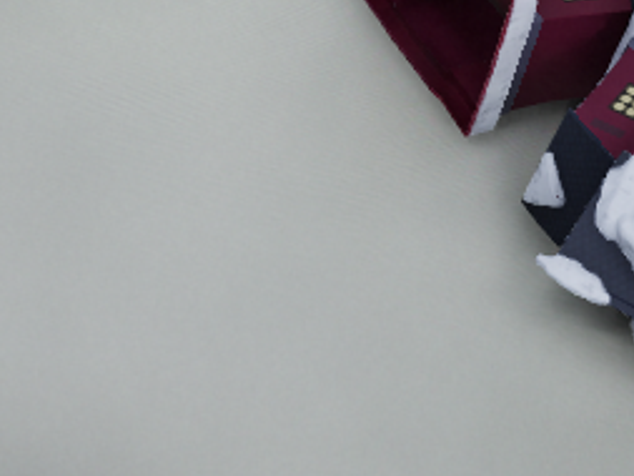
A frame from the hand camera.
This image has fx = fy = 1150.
the spot at <382, 284> depth estimate	38.8 cm.
front-most of the spot at <101, 394>, the spot at <449, 78>	The spot at <101, 394>.
the spot at <592, 231> observed depth	36.6 cm.
the spot at <519, 236> depth	41.4 cm.
the spot at <294, 279> depth estimate	38.3 cm.
